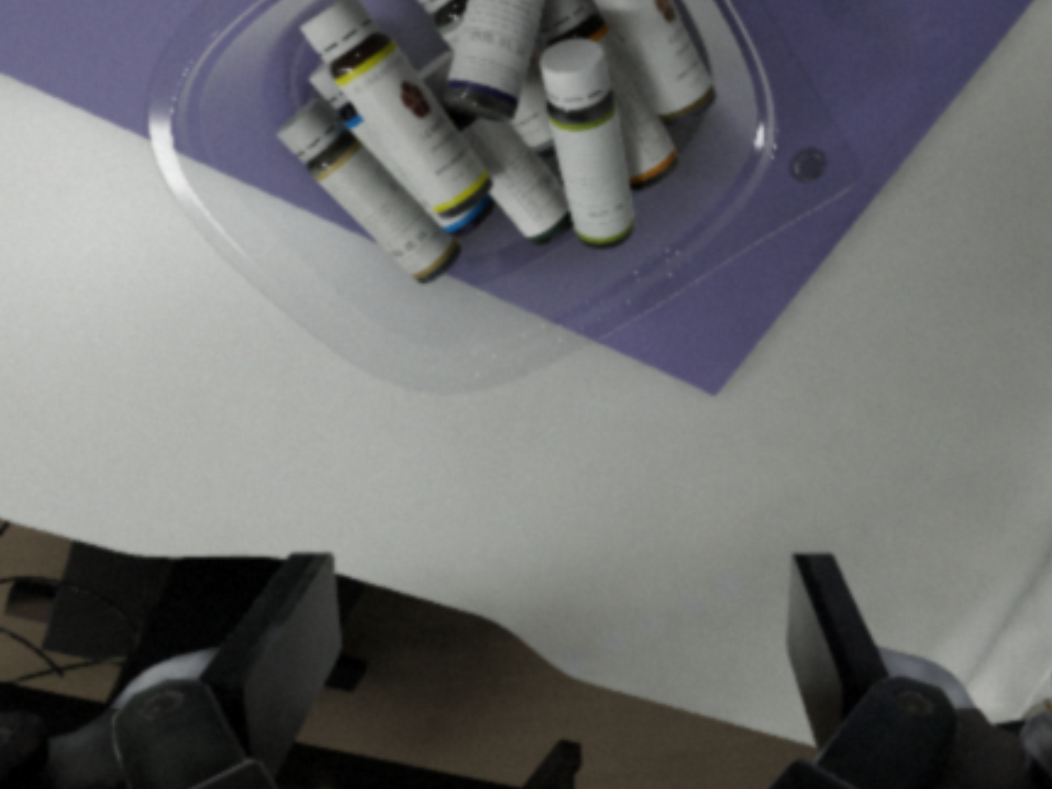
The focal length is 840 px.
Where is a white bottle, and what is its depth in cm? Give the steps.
Location: (594, 213)
Edges: (561, 176), (626, 165)
Size in the image = sqrt((626 - 561)**2 + (176 - 165)**2) = 66 px
Physical size ~ 2.3 cm
Distance from the camera = focal length * physical size / size in the image = 840 * 2.3 / 66 = 29.3 cm
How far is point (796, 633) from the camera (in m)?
0.149
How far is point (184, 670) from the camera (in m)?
0.125
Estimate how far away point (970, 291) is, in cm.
38.9
